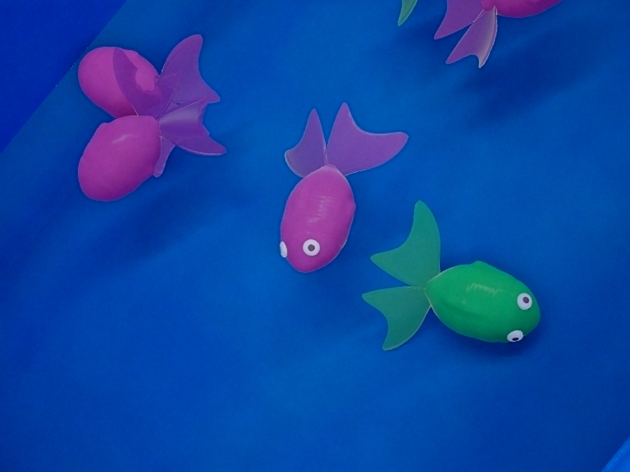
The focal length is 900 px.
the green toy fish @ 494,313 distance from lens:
20.0 centimeters.
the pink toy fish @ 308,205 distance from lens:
20.1 centimeters.
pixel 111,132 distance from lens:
22.6 centimeters.
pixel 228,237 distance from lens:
24.5 centimeters.
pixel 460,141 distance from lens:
22.9 centimeters.
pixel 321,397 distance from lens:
22.3 centimeters.
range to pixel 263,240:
24.1 centimeters.
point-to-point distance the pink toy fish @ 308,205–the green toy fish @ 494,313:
4.8 centimeters.
